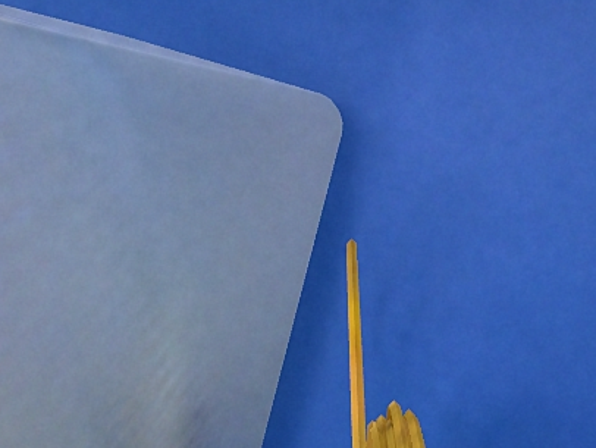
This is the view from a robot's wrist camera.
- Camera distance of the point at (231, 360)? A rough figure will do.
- Approx. 0.14m.
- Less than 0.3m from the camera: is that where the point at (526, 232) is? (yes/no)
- Yes.
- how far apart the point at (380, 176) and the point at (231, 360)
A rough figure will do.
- Approx. 0.06m.
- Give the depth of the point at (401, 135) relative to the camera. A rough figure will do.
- Approx. 0.14m.
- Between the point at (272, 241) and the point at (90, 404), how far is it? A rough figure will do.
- Approx. 0.05m.
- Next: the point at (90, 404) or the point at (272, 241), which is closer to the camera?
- The point at (90, 404).
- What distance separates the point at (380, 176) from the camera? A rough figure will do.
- Approx. 0.15m.
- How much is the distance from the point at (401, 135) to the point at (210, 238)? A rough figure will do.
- Approx. 0.06m.
